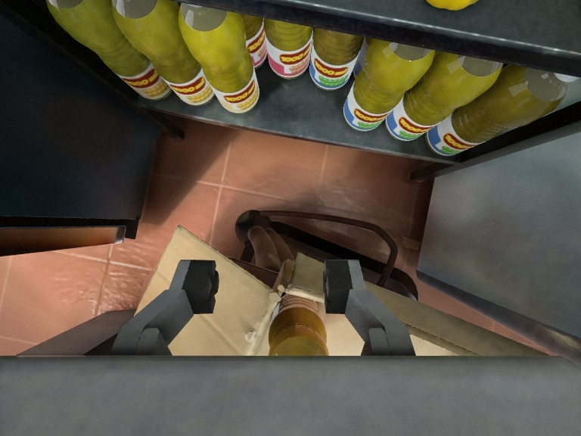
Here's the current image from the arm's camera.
The camera is separated from the litre oil bottle at (218, 40) by fourteen inches.
The camera is separated from the surface at (476, 366) by three inches.
The camera is separated from the surface at (523, 412) by three inches.
The camera is separated from the surface at (107, 319) by thirty inches.
The camera is separated from the surface at (466, 230) by twenty-three inches.
The camera is separated from the surface at (464, 330) by twelve inches.
